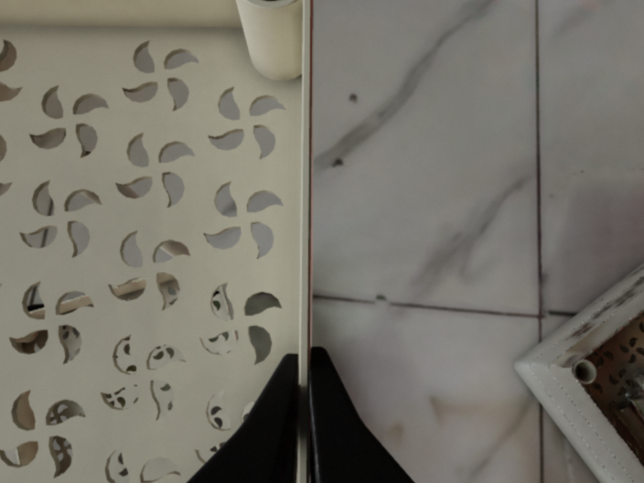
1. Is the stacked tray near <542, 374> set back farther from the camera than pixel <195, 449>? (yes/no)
Yes.
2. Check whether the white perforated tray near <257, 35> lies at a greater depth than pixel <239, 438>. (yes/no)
Yes.
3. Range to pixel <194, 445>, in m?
It's about 0.126 metres away.
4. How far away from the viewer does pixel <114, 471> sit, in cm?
About 41.3 centimetres.
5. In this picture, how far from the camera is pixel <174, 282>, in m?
I'd say 0.449 metres.
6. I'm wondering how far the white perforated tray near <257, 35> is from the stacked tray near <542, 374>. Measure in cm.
Approximately 40.5 centimetres.
